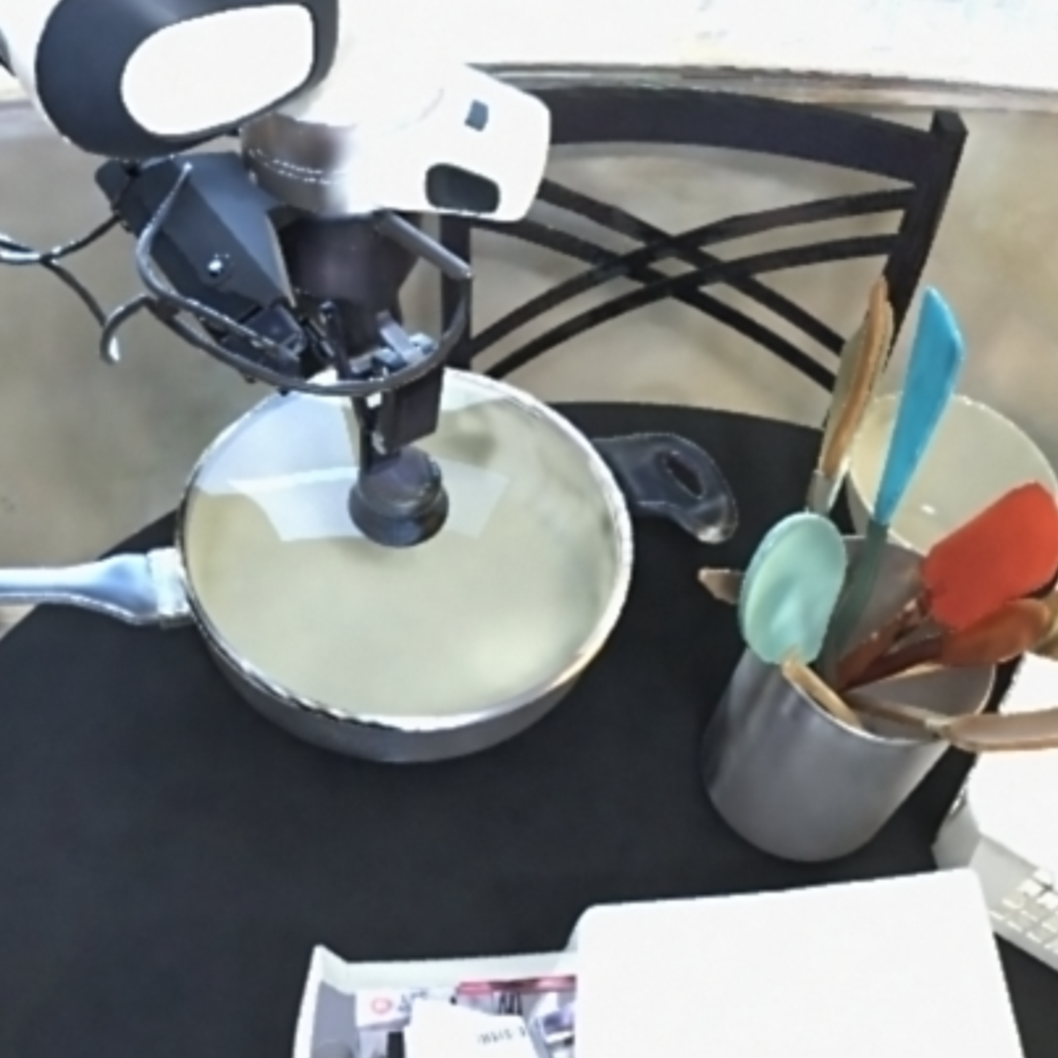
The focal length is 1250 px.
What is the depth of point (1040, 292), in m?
1.289
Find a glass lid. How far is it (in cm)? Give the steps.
Position in the image: (442, 631)
Edge pixels: (181, 584), (629, 522)
Size in the image = sqrt((629 - 181)^2 + (584 - 522)^2) = 452 px
Actual size: about 27.1 cm
Distance from the camera = focal length * actual size / size in the image = 1250 * 27.1 / 452 = 74.9 cm
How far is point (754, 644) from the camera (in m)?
0.546
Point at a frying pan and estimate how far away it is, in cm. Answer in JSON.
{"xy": [137, 594], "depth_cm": 72.2}
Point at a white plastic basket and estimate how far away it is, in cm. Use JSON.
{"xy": [1056, 825], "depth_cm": 68.9}
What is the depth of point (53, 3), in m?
0.378
